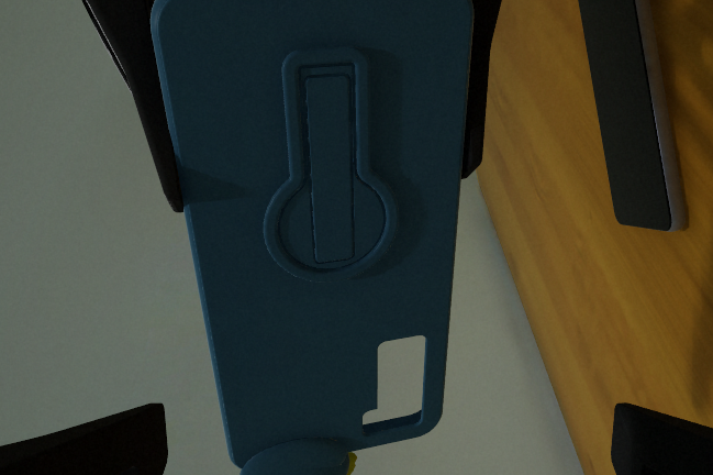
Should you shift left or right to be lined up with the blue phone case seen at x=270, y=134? left
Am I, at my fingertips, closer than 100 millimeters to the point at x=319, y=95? yep
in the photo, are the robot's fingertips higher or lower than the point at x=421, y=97 lower
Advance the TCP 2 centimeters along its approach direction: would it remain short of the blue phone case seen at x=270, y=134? yep
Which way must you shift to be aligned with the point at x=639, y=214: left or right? right
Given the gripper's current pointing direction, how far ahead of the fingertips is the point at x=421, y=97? about 4.0 centimeters
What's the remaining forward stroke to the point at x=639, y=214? about 21.1 centimeters
